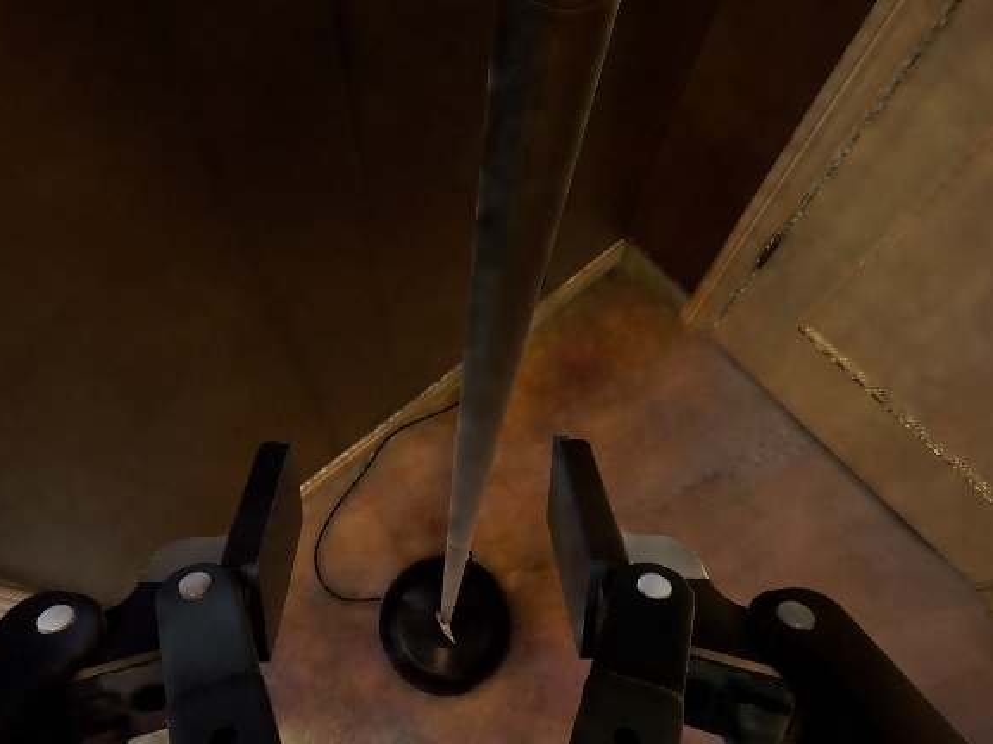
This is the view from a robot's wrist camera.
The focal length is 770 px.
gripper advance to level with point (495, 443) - 9.0 centimetres
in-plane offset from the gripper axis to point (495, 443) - right: 2.5 centimetres, then down: 5.4 centimetres
